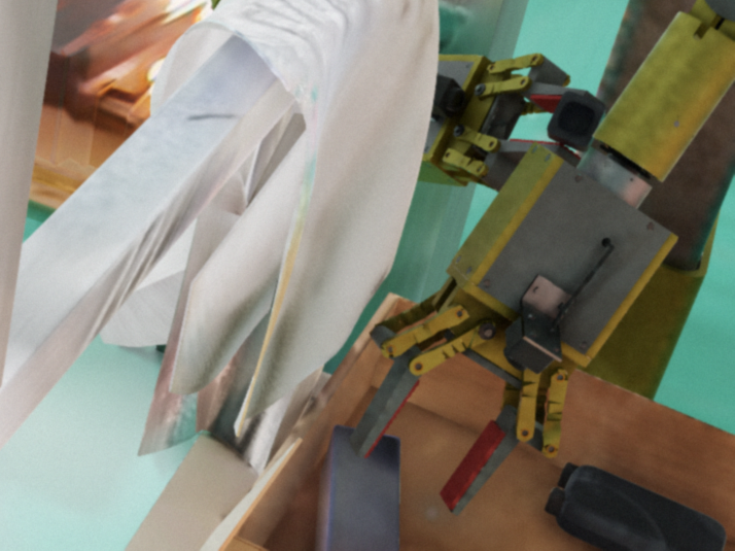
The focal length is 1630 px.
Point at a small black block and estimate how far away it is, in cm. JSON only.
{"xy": [586, 113], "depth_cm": 110.0}
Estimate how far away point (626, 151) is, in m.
0.924
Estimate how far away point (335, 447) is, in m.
1.025
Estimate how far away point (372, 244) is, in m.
0.939
